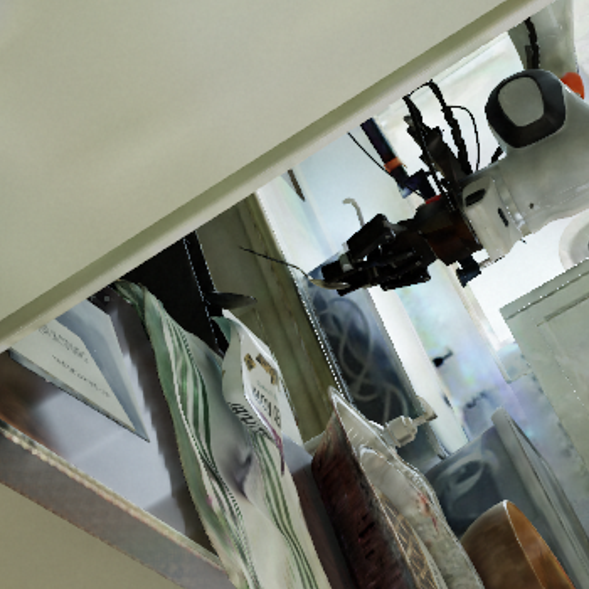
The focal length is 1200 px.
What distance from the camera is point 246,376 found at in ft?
3.514

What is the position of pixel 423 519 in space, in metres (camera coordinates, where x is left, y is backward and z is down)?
(-0.144, -1.414, 0.253)

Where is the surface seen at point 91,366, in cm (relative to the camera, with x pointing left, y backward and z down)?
(15.2, -89.7, 5.4)

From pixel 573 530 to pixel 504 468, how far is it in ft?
0.530

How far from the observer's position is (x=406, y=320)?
2801mm

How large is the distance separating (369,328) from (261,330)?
0.771ft

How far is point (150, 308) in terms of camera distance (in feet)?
3.391

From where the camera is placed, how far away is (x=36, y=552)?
37.18 inches

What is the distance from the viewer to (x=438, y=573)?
4.560 ft

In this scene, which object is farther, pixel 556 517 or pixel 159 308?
pixel 556 517

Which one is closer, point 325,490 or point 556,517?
point 325,490

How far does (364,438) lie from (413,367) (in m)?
1.185

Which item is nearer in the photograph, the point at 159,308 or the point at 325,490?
the point at 159,308

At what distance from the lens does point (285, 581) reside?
1013 mm

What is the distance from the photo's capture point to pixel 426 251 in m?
1.371

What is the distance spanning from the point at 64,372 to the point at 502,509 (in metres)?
0.767

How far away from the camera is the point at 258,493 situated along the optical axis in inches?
42.24

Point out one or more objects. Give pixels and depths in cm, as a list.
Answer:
- food container (352,525): 123.2 cm
- green striped towel (285,574): 101.9 cm
- packet (239,379): 106.0 cm
